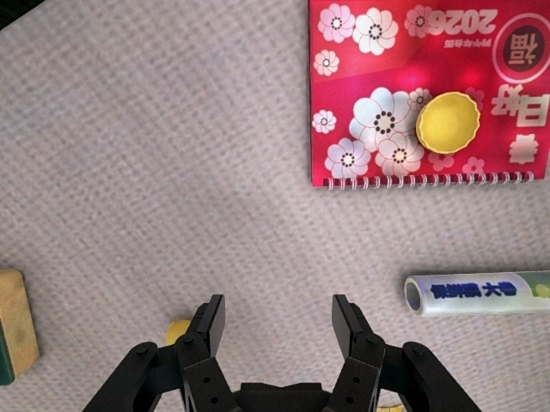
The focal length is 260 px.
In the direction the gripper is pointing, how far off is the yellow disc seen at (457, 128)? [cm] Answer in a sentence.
Along where the gripper points, the separation between its tips and the yellow disc seen at (457, 128) is 8.0 cm.
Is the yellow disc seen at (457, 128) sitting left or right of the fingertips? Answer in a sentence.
To reach the yellow disc seen at (457, 128), the hand has to go right.
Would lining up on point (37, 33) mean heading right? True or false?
False.
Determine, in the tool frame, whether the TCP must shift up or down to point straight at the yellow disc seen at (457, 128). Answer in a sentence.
For pointing at the yellow disc seen at (457, 128), the required vertical shift in gripper coordinates is up.
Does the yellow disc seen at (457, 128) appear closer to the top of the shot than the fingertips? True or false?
True.
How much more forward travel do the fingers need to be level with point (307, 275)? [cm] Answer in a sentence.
To be level with point (307, 275), the gripper must still advance 10.0 cm.
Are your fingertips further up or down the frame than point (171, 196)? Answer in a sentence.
In the frame, the fingertips appear further down.
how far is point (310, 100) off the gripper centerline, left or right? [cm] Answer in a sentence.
To line the gripper up with point (310, 100), it needs to move 2.9 cm right.
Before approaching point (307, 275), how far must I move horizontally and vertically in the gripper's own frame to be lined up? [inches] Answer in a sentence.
The sideways and vertical offset from the gripper's axis to point (307, 275) is 1.2 in right and 1.2 in down.
